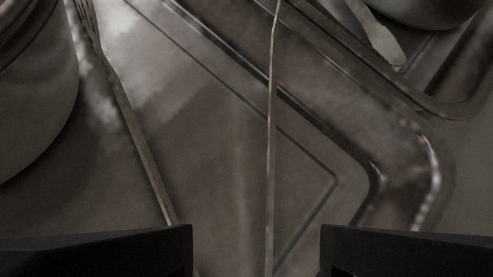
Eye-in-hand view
How far across, left or right, is the point at (x=6, y=88) from the jaws? Reply in plain English.
Just about 10.1 cm to the left.
Is the point at (x=310, y=97) to the gripper's left or to its right? Reply in plain English.
My answer: right.
Need to align with the point at (x=220, y=91): what's my horizontal and vertical correction? Reply in plain English.
2.1 cm to the left and 3.8 cm up in the tool frame.
Tool tip moves 8 cm along its heading. Still short of the point at (x=220, y=91) afterwards?
yes
Would the gripper still be short of the point at (x=310, y=97) after advancing 26 cm in the direction it points?
no
